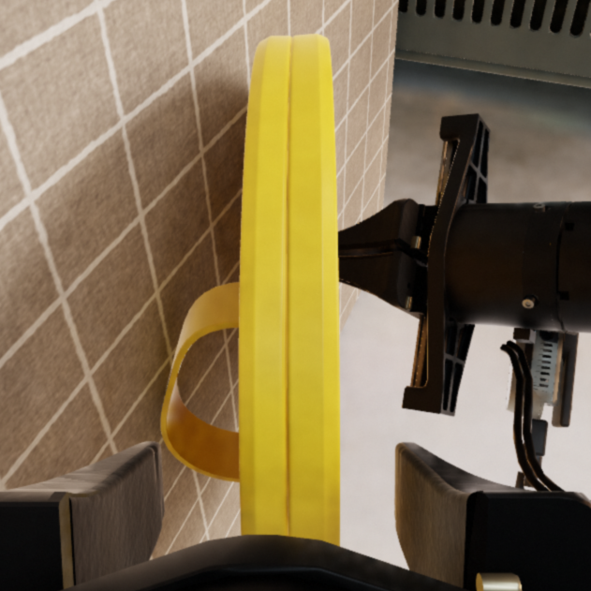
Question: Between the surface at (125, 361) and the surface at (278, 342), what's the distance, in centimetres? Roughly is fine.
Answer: 13 cm

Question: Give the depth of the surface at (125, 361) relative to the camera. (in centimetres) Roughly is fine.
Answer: 28 cm

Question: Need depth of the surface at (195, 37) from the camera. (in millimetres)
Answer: 270 mm

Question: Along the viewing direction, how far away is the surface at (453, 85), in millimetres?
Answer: 977 mm

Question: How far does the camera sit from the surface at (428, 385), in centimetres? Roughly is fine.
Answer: 32 cm

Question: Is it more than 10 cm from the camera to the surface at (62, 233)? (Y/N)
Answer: Y

